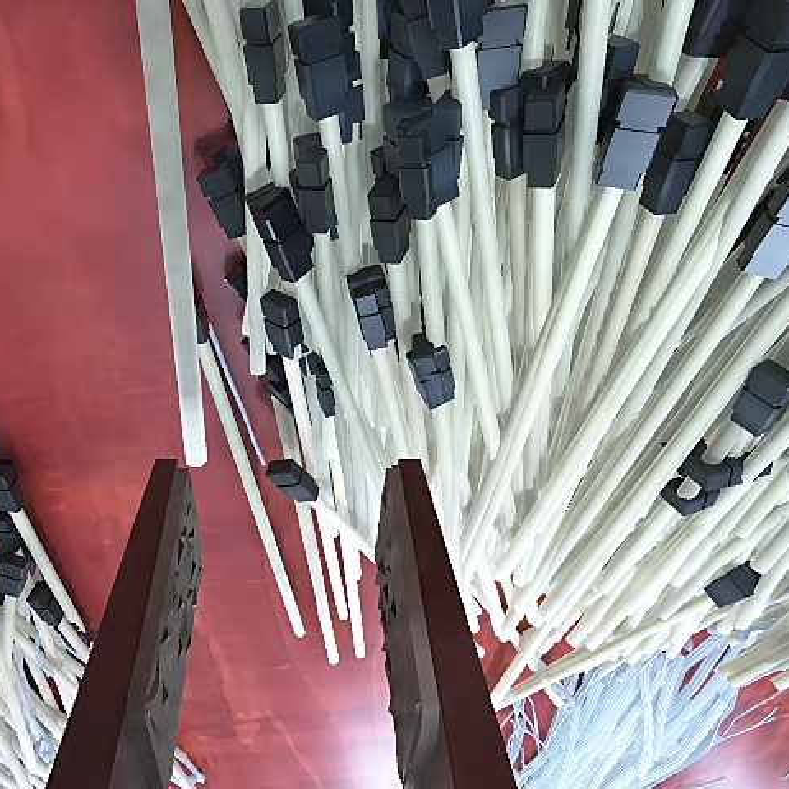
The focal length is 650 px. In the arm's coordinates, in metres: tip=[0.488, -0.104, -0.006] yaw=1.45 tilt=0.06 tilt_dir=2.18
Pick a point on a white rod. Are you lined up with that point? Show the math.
White rod: pixel (183, 344)
Where the gripper would land: (278, 271)
Gap right in the picture: about -0.020 m
Gap up in the picture: about 0.013 m (measured in the arm's xy plane; from this camera angle, the point appears below the landing spot)
Picture right, in the arm's axes = (cos(yaw), sin(yaw)) = (cos(1.45), sin(1.45)) = (0.121, 0.993)
Picture up, in the arm's axes = (-sin(yaw), cos(yaw)) = (-0.993, 0.121)
Move = gap right * picture right + gap up * picture up = -0.020 * (0.121, 0.993) + 0.013 * (-0.993, 0.121) = (-0.015, -0.018) m
Goal = tip + move = (0.488, -0.104) + (-0.015, -0.018) = (0.473, -0.122) m
Length of the move = sqrt((-0.015)^2 + (-0.018)^2) = 0.023 m
Lined up (within 0.02 m)? 0.023 >= 0.02, so no
